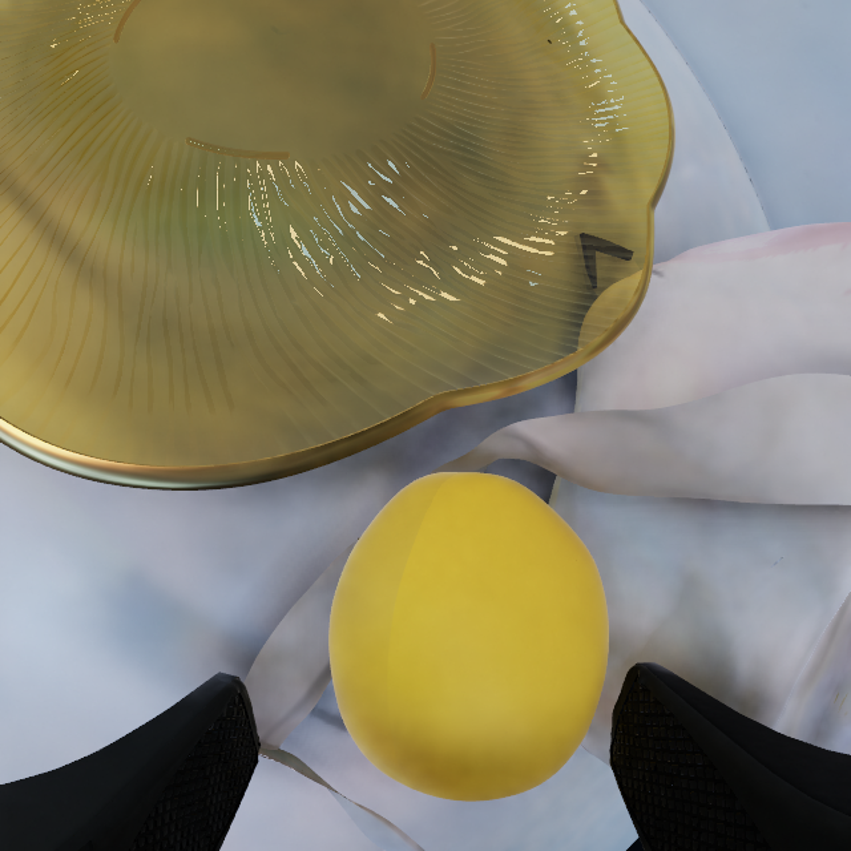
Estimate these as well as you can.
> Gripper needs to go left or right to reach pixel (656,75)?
The answer is right.
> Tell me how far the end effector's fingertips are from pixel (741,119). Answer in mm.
Approximately 388 millimeters.
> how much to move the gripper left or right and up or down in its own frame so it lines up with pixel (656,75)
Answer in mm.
Go 82 millimeters to the right and 180 millimeters up.
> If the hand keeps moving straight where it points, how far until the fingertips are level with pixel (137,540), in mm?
Around 18 millimeters to go.
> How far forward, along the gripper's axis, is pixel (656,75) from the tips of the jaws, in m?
0.050 meters from the fingertips.
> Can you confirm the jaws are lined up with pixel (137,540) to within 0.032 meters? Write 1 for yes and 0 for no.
0
